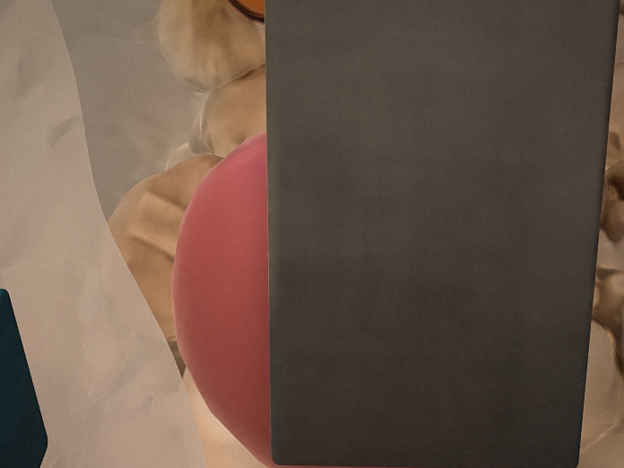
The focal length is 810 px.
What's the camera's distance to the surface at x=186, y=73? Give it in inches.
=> 13.2 in
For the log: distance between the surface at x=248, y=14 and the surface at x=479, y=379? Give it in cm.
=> 28.2 cm
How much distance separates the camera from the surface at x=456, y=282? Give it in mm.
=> 56 mm
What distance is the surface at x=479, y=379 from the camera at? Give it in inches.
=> 2.3 in
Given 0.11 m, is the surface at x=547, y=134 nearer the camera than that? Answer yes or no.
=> Yes
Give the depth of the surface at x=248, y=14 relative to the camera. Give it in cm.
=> 31.9 cm
